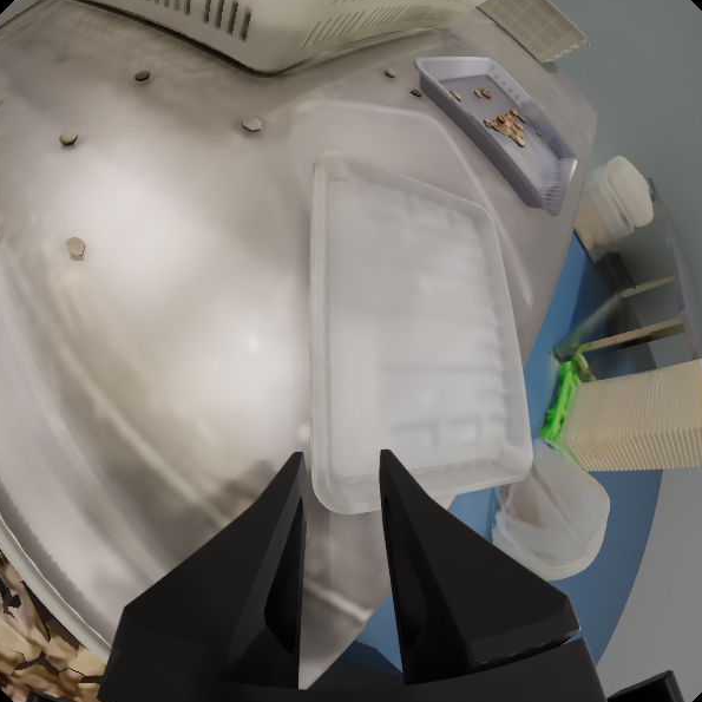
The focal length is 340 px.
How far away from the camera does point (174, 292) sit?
0.129 m

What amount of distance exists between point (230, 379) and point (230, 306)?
0.032 m

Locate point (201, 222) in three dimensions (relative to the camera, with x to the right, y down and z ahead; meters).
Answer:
(-0.070, -0.060, 0.139)

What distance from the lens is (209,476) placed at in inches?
4.73

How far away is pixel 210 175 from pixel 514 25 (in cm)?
113.6

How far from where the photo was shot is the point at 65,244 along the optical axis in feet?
0.354

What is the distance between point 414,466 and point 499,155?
26.8 centimetres

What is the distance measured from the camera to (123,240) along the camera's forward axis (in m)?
0.121

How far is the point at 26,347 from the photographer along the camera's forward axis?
9.4cm

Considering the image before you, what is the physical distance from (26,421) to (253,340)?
10.8 cm

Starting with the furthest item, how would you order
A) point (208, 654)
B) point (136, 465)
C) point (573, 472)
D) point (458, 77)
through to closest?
point (573, 472), point (458, 77), point (136, 465), point (208, 654)

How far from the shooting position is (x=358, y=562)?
0.138 metres

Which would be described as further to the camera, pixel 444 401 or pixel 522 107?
pixel 522 107

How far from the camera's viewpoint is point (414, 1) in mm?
186

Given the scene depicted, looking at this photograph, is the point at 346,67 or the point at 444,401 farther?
the point at 346,67

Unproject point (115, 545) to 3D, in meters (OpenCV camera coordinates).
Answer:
(-0.094, 0.078, 0.095)

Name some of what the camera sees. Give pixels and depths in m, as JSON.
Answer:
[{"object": "white plastic tray", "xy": [444, 310], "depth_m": 0.189}, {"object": "beige basket", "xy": [540, 24], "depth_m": 0.527}, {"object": "slices", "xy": [507, 126], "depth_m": 0.303}, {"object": "grey plastic tray", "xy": [544, 179], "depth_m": 0.315}]

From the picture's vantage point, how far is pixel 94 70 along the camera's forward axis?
0.120m
